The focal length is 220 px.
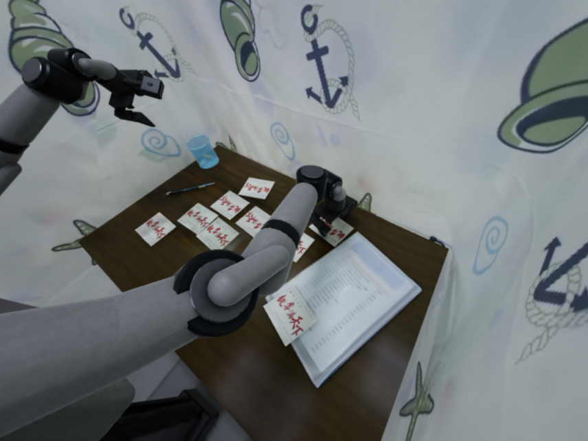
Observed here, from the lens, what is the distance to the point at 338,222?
66.6cm

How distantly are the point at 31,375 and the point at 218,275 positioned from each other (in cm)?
11.7

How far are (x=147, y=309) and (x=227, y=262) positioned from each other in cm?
7.6

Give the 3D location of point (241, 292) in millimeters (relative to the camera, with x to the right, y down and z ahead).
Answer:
(-49, 72, 217)

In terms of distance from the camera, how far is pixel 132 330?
0.585 feet

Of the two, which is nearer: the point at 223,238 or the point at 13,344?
the point at 13,344

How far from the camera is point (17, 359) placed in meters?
0.14

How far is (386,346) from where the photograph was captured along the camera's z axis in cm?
45.6

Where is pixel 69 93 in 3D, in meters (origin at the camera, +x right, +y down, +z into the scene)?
(-0.447, -0.255, 0.485)

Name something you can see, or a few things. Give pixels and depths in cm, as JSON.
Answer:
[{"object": "white greeting card", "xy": [285, 318], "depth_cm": 52.2}, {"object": "blue pencil cup", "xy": [203, 151], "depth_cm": 85.9}, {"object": "white document", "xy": [358, 280], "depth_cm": 54.4}]

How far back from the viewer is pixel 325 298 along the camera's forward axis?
1.759 feet

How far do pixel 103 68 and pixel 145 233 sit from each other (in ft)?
1.47

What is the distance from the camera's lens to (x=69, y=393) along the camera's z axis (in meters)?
0.16

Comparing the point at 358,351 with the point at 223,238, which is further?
the point at 223,238

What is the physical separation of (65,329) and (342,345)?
456mm

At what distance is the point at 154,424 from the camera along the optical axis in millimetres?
607

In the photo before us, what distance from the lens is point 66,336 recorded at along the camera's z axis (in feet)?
0.52

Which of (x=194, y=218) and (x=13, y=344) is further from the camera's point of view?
(x=194, y=218)
